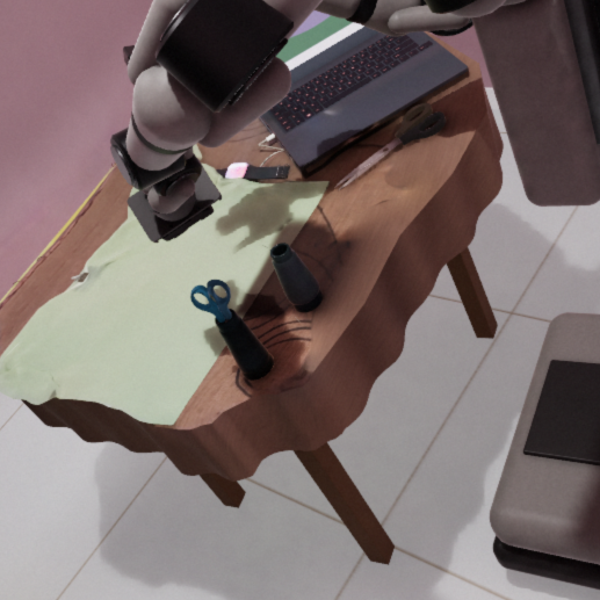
**How far away from the viewer does the black tapered hollow cylinder @ 233,337 sit? Use meters. Number only.**
1.12

**What is the distance between the smartwatch @ 262,173 and the black tapered hollow cylinder @ 233,337, measured point to point? Use meters. Number only.**
0.45

**Would the point at 439,2 be more than 1.8 m from the camera in this shot?**
Nope.

**Would the smartwatch @ 262,173 be more than 0.9 m from the camera in this shot?**
Yep.

**Answer this for the image: the large scissors @ 417,129 closer to the camera than the dark tapered hollow cylinder @ 295,291?**
Nope.

**From this vantage point, how far off is the small blue scissors @ 216,310? Use meters. Number only.**
1.10

